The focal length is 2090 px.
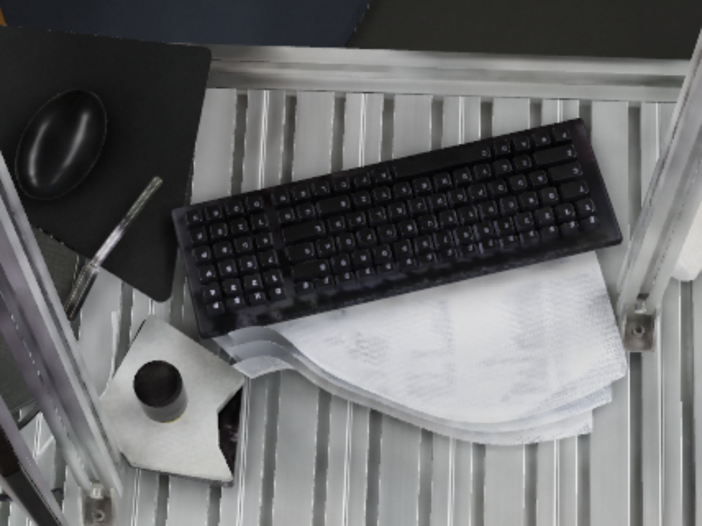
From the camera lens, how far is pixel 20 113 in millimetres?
1701

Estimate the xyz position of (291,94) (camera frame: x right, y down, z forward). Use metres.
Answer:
(-0.049, -0.139, 1.715)

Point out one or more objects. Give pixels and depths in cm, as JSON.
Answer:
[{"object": "emergency stop button", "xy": [171, 385], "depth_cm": 152.7}, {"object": "black keyboard", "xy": [309, 248], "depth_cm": 163.1}, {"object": "black computer mouse", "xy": [69, 122], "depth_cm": 165.9}]

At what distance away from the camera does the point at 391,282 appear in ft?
5.314

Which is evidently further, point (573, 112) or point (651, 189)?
point (573, 112)

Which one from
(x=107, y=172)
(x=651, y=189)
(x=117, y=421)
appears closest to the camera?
(x=651, y=189)

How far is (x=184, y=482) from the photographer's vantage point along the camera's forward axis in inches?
62.67

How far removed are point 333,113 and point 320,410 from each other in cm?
25.3

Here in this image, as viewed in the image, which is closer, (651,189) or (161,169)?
(651,189)

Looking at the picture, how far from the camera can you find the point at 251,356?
1580mm

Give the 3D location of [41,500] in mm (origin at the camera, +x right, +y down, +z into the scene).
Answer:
(-173, 133, 1168)

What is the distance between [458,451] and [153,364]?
0.246m

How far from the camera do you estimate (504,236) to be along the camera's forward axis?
163.5 cm

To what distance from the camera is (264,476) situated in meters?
1.602

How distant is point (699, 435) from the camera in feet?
5.243

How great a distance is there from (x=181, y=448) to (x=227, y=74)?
0.330 meters

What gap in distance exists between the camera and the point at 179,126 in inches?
66.70

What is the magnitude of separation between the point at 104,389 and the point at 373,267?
0.751ft
